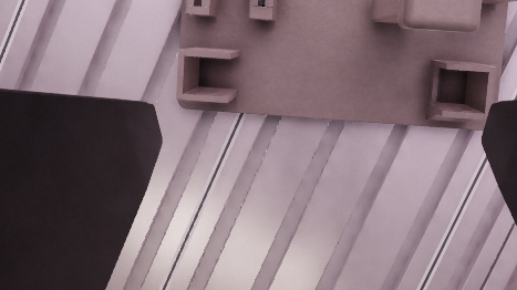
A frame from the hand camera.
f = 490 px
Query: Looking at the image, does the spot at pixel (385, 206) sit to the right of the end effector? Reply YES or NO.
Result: YES
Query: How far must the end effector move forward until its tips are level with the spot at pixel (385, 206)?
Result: 5.1 inches
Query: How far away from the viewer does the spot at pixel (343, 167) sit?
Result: 12.9 inches
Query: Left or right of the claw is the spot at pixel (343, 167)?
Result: Right
